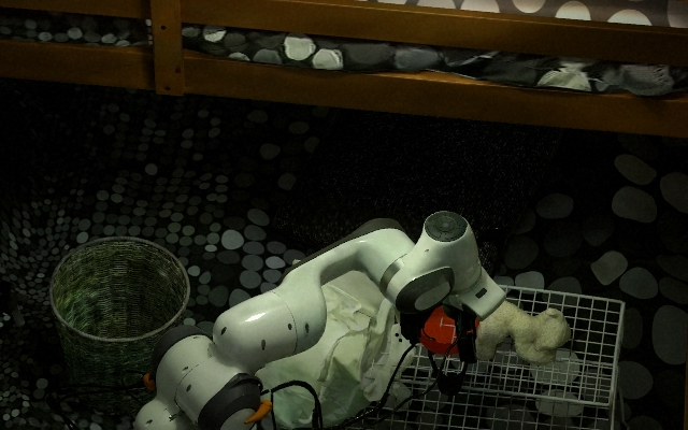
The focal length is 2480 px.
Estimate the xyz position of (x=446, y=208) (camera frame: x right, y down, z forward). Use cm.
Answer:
(20.9, -1.4, 505.6)

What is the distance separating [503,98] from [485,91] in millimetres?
36

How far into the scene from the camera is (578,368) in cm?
490.2

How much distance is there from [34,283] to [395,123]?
819 mm

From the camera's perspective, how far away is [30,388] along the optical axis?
487.6 cm

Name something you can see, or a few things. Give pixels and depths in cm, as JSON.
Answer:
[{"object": "wire shelf", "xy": [619, 341], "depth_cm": 450.0}, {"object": "green wicker basket", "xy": [76, 335], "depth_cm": 464.4}, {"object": "white toy", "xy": [538, 350], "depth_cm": 443.4}]

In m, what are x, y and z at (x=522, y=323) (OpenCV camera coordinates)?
(0.320, 0.193, 4.433)

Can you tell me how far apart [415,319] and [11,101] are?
4.839 feet

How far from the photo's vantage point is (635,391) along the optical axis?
16.039 feet

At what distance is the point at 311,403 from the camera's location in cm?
445.9

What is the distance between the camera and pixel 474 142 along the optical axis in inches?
202.94

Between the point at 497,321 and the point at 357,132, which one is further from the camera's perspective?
the point at 357,132

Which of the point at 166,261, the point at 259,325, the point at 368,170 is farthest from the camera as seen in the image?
the point at 368,170

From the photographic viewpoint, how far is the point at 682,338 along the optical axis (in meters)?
4.935

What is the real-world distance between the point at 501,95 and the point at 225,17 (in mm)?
514

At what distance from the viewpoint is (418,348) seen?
194.97 inches

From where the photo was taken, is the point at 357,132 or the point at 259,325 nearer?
the point at 259,325

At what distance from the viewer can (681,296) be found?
4.976 m
